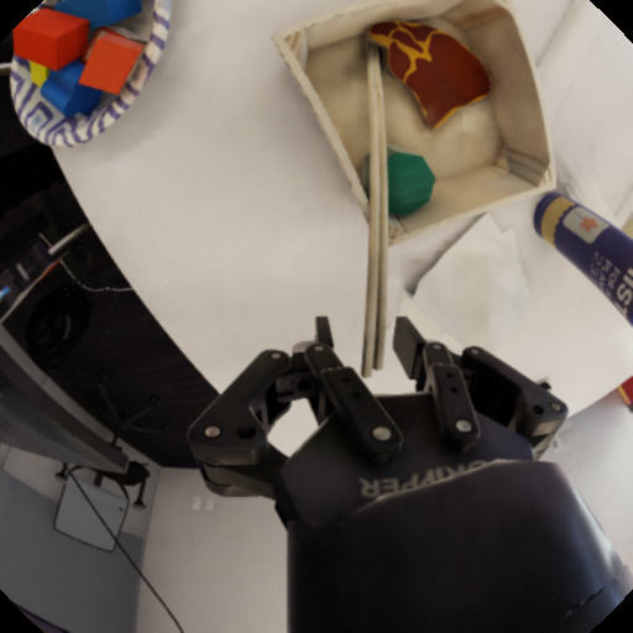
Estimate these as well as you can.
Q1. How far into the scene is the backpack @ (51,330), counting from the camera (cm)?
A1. 85.5cm

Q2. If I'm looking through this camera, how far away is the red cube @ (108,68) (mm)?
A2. 86mm

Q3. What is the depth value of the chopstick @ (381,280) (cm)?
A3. 15.4cm

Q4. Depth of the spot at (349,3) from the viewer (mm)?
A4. 105mm

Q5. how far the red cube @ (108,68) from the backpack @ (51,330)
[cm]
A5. 128.5cm

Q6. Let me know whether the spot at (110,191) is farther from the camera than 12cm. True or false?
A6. true

